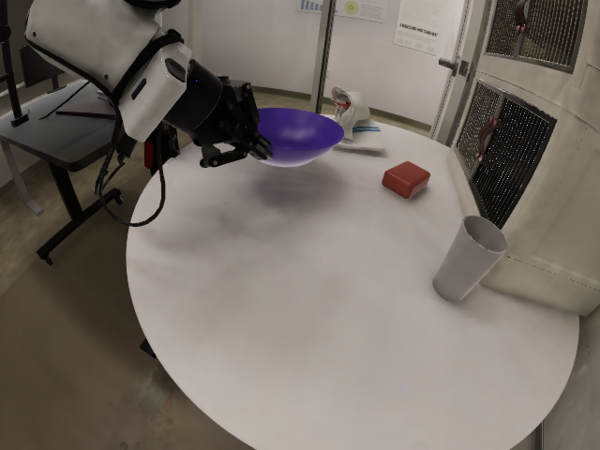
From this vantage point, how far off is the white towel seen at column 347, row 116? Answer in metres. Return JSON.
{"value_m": 0.567}
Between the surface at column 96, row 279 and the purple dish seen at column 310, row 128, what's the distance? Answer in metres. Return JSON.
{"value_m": 1.269}
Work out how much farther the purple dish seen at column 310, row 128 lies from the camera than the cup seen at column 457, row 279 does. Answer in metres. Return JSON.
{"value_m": 0.217}
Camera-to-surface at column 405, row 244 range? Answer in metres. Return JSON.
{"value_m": 0.383}
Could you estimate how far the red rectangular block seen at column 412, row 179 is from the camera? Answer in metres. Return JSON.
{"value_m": 0.468}
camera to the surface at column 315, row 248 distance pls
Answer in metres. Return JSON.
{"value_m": 0.359}
